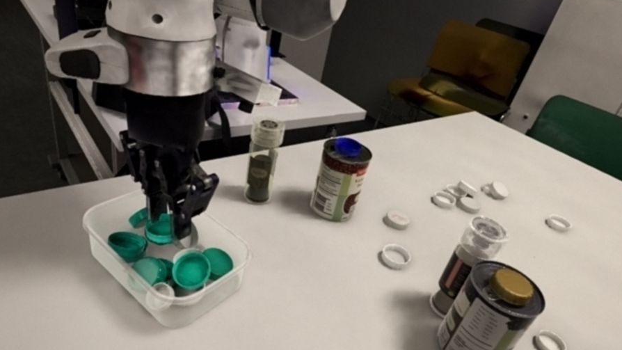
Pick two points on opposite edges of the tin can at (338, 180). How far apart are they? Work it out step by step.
Actual size ≈ 7.0 cm
Edge pixels: (317, 175), (362, 186)
Size in the image = √((362 − 317)² + (186 − 175)²) = 46 px
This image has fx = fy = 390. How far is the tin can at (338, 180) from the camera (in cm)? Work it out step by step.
Depth = focal length × actual size ÷ size in the image = 390 × 7.0 ÷ 46 = 59.3 cm
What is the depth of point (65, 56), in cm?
31.2
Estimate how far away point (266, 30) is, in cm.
38.9
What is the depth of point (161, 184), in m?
0.40
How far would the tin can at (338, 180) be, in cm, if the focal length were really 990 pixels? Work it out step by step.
Depth = focal length × actual size ÷ size in the image = 990 × 7.0 ÷ 46 = 150.7 cm
